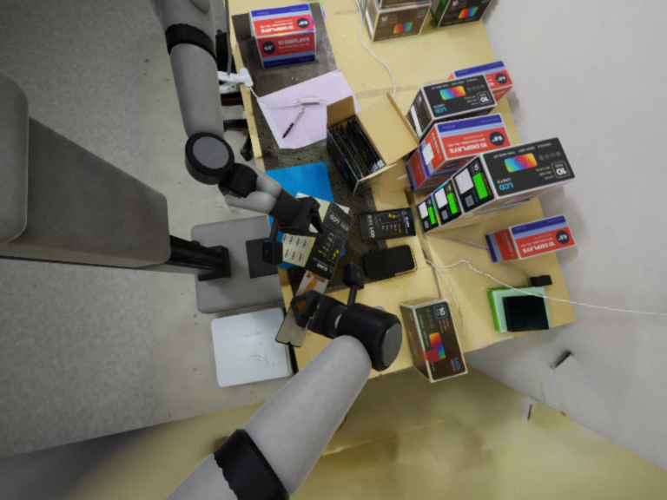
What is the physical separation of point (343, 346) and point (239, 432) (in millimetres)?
107

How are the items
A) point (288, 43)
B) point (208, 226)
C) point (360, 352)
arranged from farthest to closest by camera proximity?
point (208, 226) > point (288, 43) > point (360, 352)

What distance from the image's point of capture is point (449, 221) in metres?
0.562

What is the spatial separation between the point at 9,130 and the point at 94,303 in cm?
154.0

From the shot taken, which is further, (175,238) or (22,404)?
(22,404)

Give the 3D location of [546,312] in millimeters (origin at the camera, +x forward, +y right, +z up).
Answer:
(658, 622, -184)

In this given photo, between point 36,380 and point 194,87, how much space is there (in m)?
1.909

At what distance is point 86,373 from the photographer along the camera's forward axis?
1.232 metres

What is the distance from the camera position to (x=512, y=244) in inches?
24.03

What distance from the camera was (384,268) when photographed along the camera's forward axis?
65.6cm

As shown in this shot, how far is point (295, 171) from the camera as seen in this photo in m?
0.693

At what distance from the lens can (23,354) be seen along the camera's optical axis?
1.227 m

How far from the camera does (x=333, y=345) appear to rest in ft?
0.763

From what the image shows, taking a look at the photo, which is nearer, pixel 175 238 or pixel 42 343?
pixel 175 238

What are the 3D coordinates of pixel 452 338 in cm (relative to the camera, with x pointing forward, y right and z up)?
(55.7, 29.5, -22.0)

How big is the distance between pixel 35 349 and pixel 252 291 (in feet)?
4.151

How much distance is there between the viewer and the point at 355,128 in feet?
2.083
